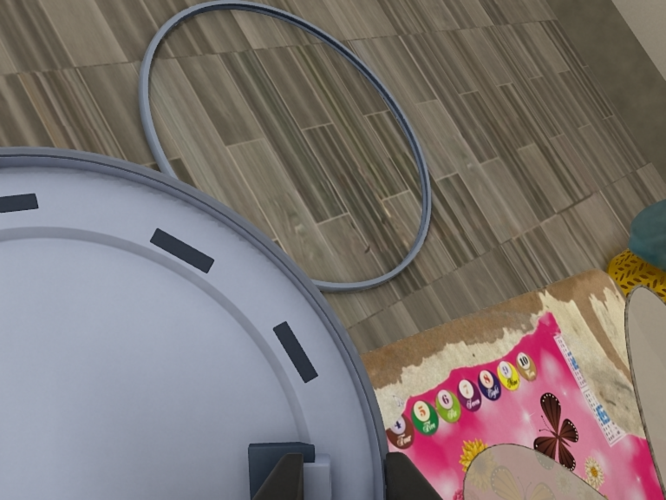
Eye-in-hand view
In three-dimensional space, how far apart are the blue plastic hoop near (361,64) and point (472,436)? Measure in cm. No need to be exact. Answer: About 74 centimeters, straight-line.
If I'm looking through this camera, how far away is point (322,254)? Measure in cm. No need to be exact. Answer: The depth is 85 centimeters.
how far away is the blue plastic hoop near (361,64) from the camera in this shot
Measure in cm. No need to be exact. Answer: About 106 centimeters.
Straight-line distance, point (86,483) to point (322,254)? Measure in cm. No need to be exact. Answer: 74 centimeters
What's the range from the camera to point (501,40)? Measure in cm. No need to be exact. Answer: Around 140 centimeters.
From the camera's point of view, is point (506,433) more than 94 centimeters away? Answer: no
